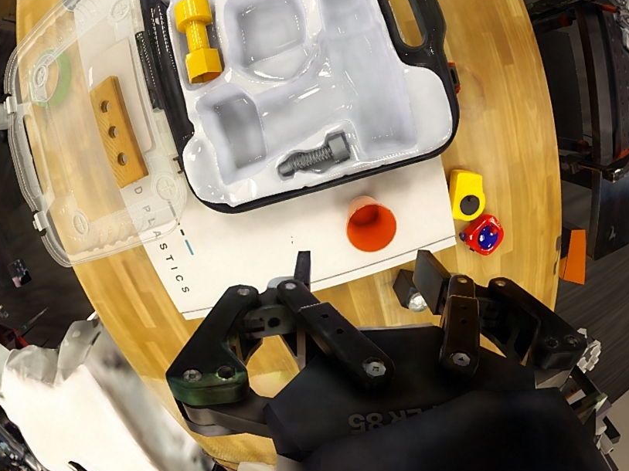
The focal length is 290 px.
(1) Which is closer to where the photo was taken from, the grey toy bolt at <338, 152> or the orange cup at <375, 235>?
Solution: the grey toy bolt
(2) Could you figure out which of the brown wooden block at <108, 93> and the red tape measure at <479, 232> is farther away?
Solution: the red tape measure
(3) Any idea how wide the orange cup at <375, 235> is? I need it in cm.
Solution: 4.1 centimetres
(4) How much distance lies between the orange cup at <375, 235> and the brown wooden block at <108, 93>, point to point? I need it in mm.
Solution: 298 millimetres
